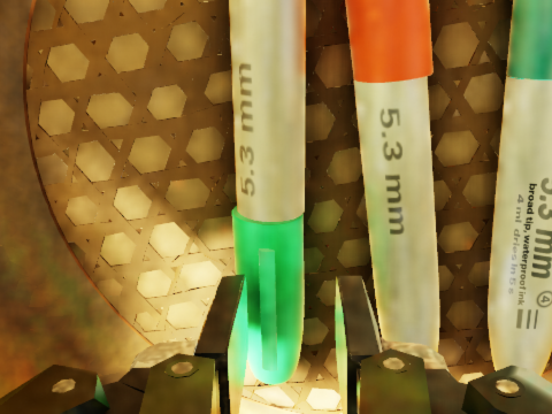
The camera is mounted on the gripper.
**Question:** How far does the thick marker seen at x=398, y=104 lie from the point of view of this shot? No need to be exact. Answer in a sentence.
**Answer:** The depth of the thick marker seen at x=398, y=104 is 13 cm.

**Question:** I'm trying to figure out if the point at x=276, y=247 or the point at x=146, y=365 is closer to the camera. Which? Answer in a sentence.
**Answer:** Comparing the point at x=276, y=247 and the point at x=146, y=365, the smaller distance from the camera belongs to the point at x=146, y=365.

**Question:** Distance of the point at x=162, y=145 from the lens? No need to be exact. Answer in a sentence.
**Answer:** Relative to the camera, the point at x=162, y=145 sits at a depth of 16 cm.

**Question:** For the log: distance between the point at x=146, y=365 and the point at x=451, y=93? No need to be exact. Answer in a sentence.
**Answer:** The distance of the point at x=146, y=365 from the point at x=451, y=93 is about 10 cm.

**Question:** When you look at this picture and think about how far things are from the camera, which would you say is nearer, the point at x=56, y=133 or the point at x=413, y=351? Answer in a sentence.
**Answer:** Between the point at x=56, y=133 and the point at x=413, y=351, the one that comes first in depth is the point at x=413, y=351.

